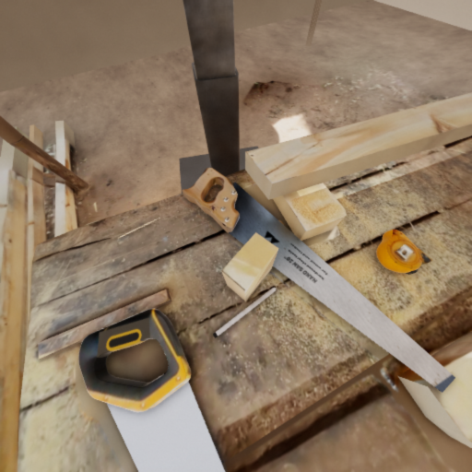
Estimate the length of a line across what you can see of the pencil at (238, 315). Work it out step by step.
Actual size ≈ 13.5 cm
Edge pixels: (213, 336), (275, 287)
Apparent size = √((275 − 213)² + (336 − 287)²) = 79 px
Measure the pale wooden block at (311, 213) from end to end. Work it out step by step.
Actual size ≈ 10.1 cm
Edge pixels: (303, 189), (319, 234)
Apparent size = √((319 − 303)² + (234 − 189)²) = 48 px
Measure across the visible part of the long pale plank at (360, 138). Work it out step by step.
Actual size ≈ 10.8 cm
Edge pixels: (356, 122), (368, 168)
Apparent size = √((368 − 356)² + (168 − 122)²) = 48 px
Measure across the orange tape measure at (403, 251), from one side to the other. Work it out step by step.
Actual size ≈ 6.7 cm
Edge pixels: (388, 269), (412, 242)
Apparent size = √((412 − 388)² + (269 − 242)²) = 36 px
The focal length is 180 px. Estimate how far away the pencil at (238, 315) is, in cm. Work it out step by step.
Depth = focal length × actual size / apparent size = 180 × 13.5 / 79 = 30.8 cm
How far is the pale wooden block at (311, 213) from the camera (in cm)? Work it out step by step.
Depth = focal length × actual size / apparent size = 180 × 10.1 / 48 = 37.9 cm
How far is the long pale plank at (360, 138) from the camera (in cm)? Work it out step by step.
Depth = focal length × actual size / apparent size = 180 × 10.8 / 48 = 40.5 cm
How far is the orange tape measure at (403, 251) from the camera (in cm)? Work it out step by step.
Depth = focal length × actual size / apparent size = 180 × 6.7 / 36 = 33.5 cm
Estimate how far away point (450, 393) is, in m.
0.246
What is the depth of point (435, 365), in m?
0.254
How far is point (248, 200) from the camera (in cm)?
41.4
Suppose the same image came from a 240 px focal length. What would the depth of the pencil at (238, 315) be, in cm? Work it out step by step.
Depth = focal length × actual size / apparent size = 240 × 13.5 / 79 = 41.0 cm
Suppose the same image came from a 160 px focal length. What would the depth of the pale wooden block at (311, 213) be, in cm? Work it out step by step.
Depth = focal length × actual size / apparent size = 160 × 10.1 / 48 = 33.7 cm
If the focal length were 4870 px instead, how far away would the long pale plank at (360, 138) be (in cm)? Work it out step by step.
Depth = focal length × actual size / apparent size = 4870 × 10.8 / 48 = 1095.8 cm
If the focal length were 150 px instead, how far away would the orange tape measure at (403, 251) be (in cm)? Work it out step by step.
Depth = focal length × actual size / apparent size = 150 × 6.7 / 36 = 27.9 cm
